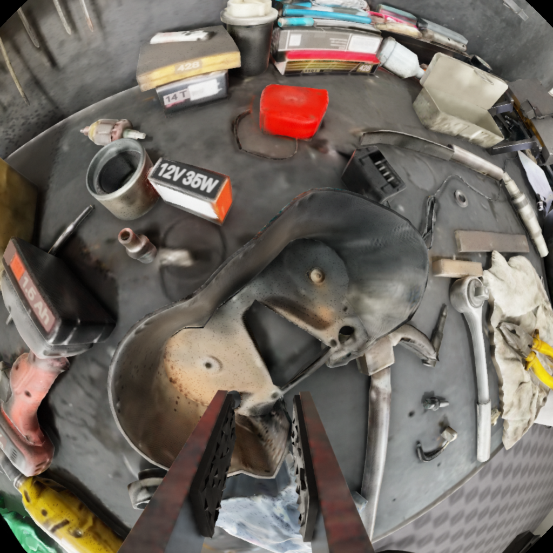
depth of the spot at (33, 394)
Answer in inches. Round it. Just the number.
Answer: 5
Camera distance of the red rounded block at (277, 102)? Answer in inches. Round it. Just the number.
Answer: 9
how far away is the small black orange box at (216, 197) from the red rounded block at (277, 102)
Answer in inches. Round it. Just the number.
Answer: 5
In this picture, how far from the camera is the small black orange box at (216, 197)? Answer in inches. Round it. Just the number.
Answer: 7
Taking the spot at (268, 261) as the closer one, how much farther is the grey rectangular container at (465, 106)? Answer in inches. Round it. Just the number.
Answer: 3
